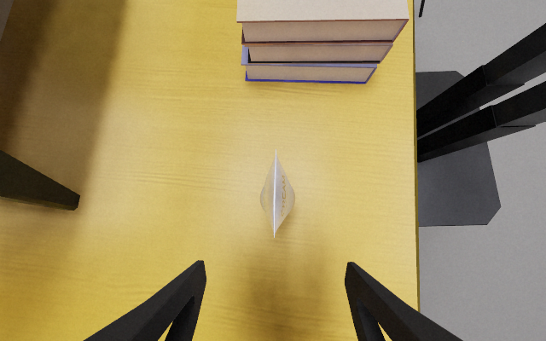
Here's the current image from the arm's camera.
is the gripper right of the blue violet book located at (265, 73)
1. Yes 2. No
1
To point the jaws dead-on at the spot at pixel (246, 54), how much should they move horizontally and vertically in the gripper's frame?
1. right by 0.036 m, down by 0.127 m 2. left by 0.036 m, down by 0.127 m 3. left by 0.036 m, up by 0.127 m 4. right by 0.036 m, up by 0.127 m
3
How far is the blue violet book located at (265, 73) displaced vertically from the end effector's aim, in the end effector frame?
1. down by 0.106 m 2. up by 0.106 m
2
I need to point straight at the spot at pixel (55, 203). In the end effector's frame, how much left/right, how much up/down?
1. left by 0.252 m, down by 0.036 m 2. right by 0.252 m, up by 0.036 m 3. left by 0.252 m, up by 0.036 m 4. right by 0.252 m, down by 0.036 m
1
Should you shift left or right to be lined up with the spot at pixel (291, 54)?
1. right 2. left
1
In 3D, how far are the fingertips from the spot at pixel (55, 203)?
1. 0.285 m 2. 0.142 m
1
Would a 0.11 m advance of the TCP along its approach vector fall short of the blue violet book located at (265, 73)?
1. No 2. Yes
2
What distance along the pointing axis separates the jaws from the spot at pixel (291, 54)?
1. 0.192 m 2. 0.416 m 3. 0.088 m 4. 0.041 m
1
